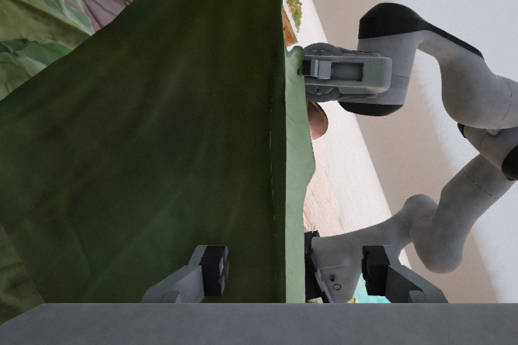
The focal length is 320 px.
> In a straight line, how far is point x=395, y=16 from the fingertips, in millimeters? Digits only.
426
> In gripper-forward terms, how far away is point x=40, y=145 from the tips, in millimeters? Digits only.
24
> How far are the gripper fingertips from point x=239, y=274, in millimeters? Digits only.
52
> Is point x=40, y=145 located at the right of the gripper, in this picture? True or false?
False
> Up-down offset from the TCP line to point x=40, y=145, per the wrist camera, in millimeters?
up by 52
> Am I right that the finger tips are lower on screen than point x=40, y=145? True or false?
True
